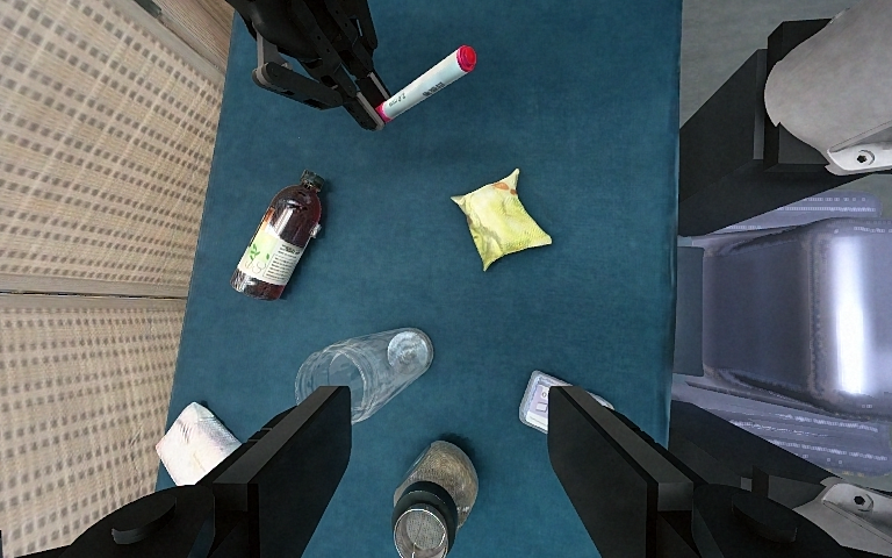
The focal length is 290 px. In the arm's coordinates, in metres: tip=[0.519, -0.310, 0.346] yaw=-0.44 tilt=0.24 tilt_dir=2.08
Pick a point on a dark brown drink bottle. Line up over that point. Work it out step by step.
Dark brown drink bottle: pixel (294, 210)
Going straight down, the gripper lands at: (492, 332)
Error right in the picture ≈ -0.259 m
Error up in the picture ≈ 0.161 m
Picture right, in the arm's axes = (cos(yaw), sin(yaw)) = (cos(-0.44), sin(-0.44)) = (0.905, -0.426)
Picture up, in the arm's axes = (-sin(yaw), cos(yaw)) = (0.426, 0.905)
Move = error right · picture right + error up · picture up = -0.259 · (0.905, -0.426) + 0.161 · (0.426, 0.905) = (-0.166, 0.256) m
Goal = tip + move = (0.519, -0.310) + (-0.166, 0.256) = (0.353, -0.054) m
Distance to move = √((-0.166)² + 0.256²) = 0.305 m
Lined up to begin with (within 0.02 m)? 0.305 ≥ 0.02, so no
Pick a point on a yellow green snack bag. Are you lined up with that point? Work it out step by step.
Yellow green snack bag: pixel (494, 231)
Going straight down, the gripper lands at: (492, 332)
Error right in the picture ≈ 0.006 m
Error up in the picture ≈ 0.126 m
Picture right, in the arm's axes = (cos(yaw), sin(yaw)) = (cos(-0.44), sin(-0.44)) = (0.905, -0.426)
Picture up, in the arm's axes = (-sin(yaw), cos(yaw)) = (0.426, 0.905)
Move = error right · picture right + error up · picture up = 0.006 · (0.905, -0.426) + 0.126 · (0.426, 0.905) = (0.059, 0.111) m
Goal = tip + move = (0.519, -0.310) + (0.059, 0.111) = (0.578, -0.199) m
Distance to move = √(0.059² + 0.111²) = 0.126 m
Lined up (within 0.02 m)? 0.126 ≥ 0.02, so no
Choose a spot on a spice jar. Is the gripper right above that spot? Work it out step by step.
Spice jar: pixel (446, 467)
Going straight down, the gripper lands at: (492, 332)
Error right in the picture ≈ -0.048 m
Error up in the picture ≈ -0.138 m
Picture right, in the arm's axes = (cos(yaw), sin(yaw)) = (cos(-0.44), sin(-0.44)) = (0.905, -0.426)
Picture up, in the arm's axes = (-sin(yaw), cos(yaw)) = (0.426, 0.905)
Move = error right · picture right + error up · picture up = -0.048 · (0.905, -0.426) + (-0.138) · (0.426, 0.905) = (-0.102, -0.104) m
Goal = tip + move = (0.519, -0.310) + (-0.102, -0.104) = (0.417, -0.414) m
Distance to move = √((-0.102)² + (-0.104)²) = 0.146 m
Lined up (within 0.02 m)? 0.146 ≥ 0.02, so no
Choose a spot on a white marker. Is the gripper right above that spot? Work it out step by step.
White marker: pixel (461, 59)
Going straight down, the gripper lands at: (492, 332)
Error right in the picture ≈ -0.010 m
Error up in the picture ≈ 0.198 m
Picture right, in the arm's axes = (cos(yaw), sin(yaw)) = (cos(-0.44), sin(-0.44)) = (0.905, -0.426)
Picture up, in the arm's axes = (-sin(yaw), cos(yaw)) = (0.426, 0.905)
Move = error right · picture right + error up · picture up = -0.010 · (0.905, -0.426) + 0.198 · (0.426, 0.905) = (0.075, 0.183) m
Goal = tip + move = (0.519, -0.310) + (0.075, 0.183) = (0.594, -0.127) m
Distance to move = √(0.075² + 0.183²) = 0.198 m
Lined up (within 0.02 m)? 0.198 ≥ 0.02, so no
